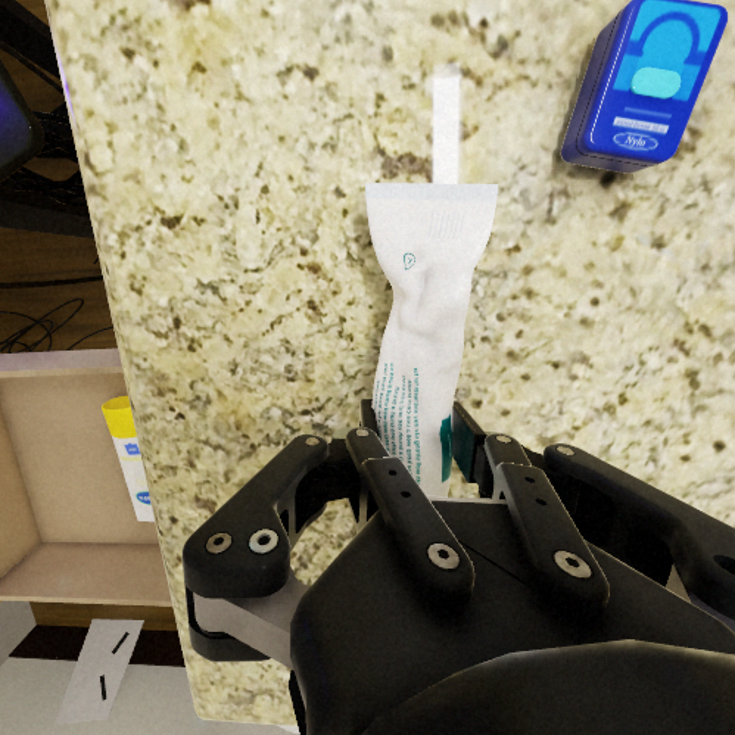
<question>Does the camera see the blue dental floss box at pixel 623,92 at a greater distance than point 33,37? True or false?</question>
<answer>False.</answer>
<question>Does the camera see point 111,21 at a greater distance than point 715,302? True or false?</question>
<answer>False.</answer>
<question>Does the camera see point 209,289 at a greater distance than point 287,614? True or false?</question>
<answer>True.</answer>
<question>Does the camera see point 264,557 at a greater distance than point 444,257? True or false?</question>
<answer>False.</answer>
<question>Distance, point 715,302 to point 264,557? In m, please.</question>
<answer>0.236</answer>
<question>Say how far point 33,37 is from the blue dental floss box at pixel 623,92. In m, please.</question>
<answer>1.107</answer>
